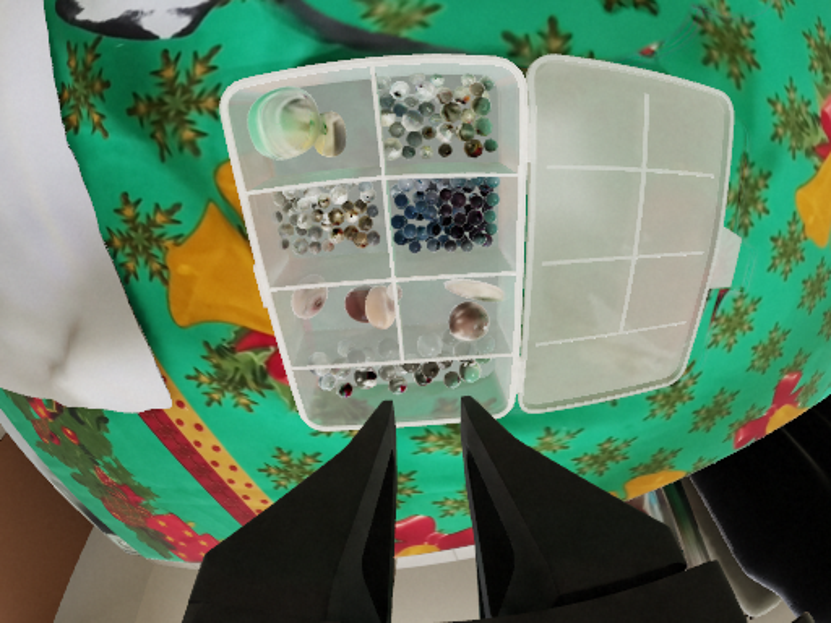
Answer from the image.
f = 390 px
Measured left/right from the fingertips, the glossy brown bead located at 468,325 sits 0.017 m to the right.
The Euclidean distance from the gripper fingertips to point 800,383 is 0.345 m.
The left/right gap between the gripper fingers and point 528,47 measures 0.038 m to the right.
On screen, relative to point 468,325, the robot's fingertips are lower.
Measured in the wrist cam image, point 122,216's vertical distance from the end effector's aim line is 0.056 m up.
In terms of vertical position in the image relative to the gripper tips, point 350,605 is further down.
